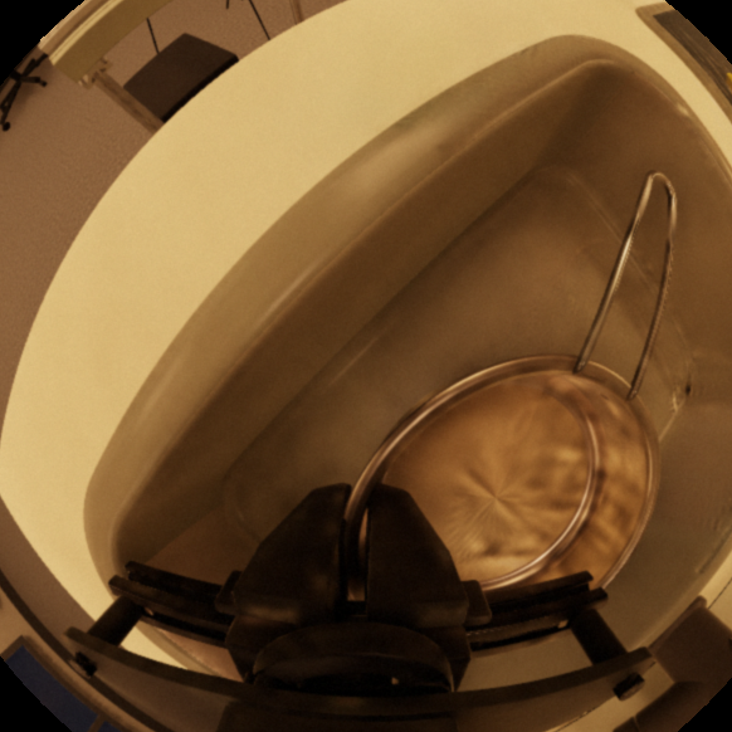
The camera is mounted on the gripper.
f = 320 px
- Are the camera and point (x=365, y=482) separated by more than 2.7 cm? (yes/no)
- yes
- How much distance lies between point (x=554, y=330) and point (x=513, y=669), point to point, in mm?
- That's roughly 147 mm.
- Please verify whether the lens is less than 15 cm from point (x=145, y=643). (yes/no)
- yes
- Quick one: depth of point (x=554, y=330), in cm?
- 11.2 cm.
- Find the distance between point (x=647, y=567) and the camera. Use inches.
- Point (x=647, y=567) sits about 3.0 in away.
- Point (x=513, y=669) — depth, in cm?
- It's about 8.4 cm away.
